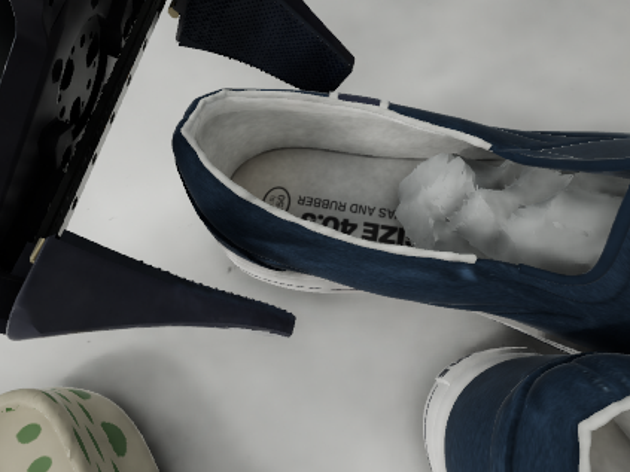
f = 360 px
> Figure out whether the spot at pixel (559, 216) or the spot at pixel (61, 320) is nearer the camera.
the spot at pixel (61, 320)
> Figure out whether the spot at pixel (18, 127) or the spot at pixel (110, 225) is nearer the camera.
the spot at pixel (18, 127)
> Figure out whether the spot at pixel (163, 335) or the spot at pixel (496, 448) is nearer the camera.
the spot at pixel (496, 448)
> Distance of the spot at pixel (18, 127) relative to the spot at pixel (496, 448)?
approx. 13.6 centimetres
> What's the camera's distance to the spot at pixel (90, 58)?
approx. 11.3 centimetres
